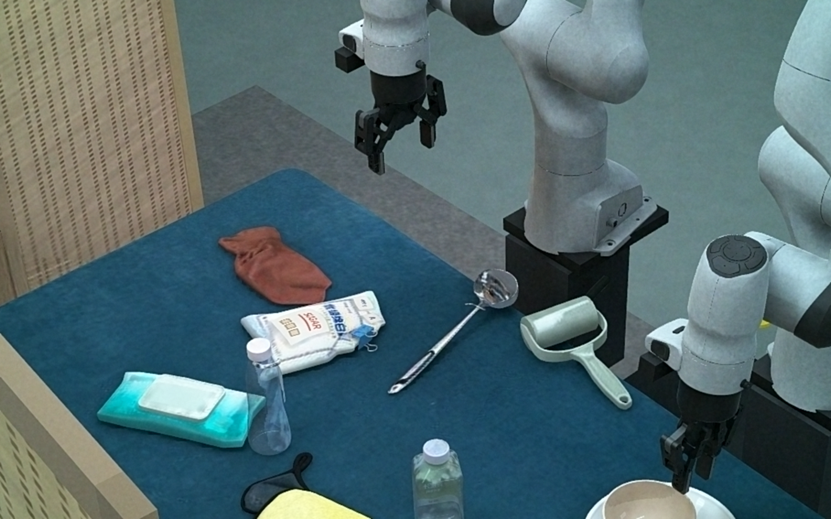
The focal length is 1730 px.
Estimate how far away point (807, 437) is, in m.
2.401
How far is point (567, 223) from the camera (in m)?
2.658
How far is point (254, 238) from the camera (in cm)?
274.6
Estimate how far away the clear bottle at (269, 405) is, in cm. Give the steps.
Physical span ≈ 4.7 cm
Opposite edges: (248, 408), (283, 404)
Apparent span = √((283 - 248)² + (408 - 404)²) = 35 px
Distance from the camera = focal length × physical span / apparent span = 1730 × 4.7 / 35 = 232.3 cm
